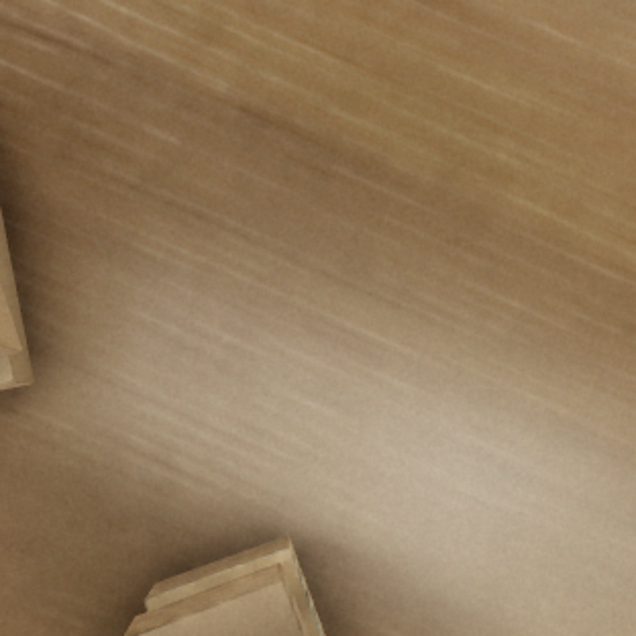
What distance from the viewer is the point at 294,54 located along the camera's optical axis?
17.5cm

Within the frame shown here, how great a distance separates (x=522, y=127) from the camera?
0.578 feet

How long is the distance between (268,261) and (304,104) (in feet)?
0.111

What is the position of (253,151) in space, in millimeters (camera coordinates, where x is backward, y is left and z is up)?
(-172, 14, 34)

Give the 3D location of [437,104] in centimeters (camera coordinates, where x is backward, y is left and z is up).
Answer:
(-17.6, -2.5, 4.4)

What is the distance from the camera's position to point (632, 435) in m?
0.170

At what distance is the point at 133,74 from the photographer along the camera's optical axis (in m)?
0.172

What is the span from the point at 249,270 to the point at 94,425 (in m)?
0.046

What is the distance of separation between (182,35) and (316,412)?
0.276ft

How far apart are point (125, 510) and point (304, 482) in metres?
0.038

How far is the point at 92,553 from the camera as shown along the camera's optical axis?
0.160 metres

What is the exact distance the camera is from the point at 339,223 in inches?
6.75

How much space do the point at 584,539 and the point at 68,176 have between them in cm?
13.1

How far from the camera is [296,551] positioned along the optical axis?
163 millimetres

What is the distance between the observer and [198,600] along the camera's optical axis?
139 millimetres

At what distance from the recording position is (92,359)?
0.165m

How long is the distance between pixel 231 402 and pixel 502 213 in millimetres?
69

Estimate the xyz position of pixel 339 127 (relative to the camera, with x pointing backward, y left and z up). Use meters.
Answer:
(-0.174, -0.004, 0.039)
